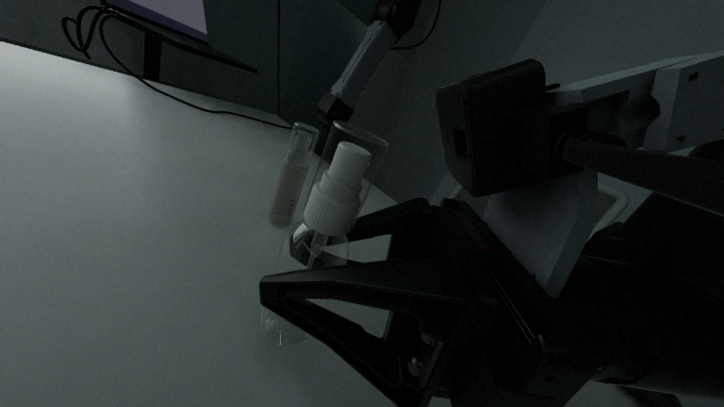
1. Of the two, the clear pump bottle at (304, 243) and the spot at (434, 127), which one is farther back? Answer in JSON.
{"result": "spot at (434, 127)"}
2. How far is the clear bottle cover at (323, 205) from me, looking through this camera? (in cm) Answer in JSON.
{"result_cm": 8.7}
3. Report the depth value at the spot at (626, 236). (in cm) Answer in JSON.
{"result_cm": 10.1}
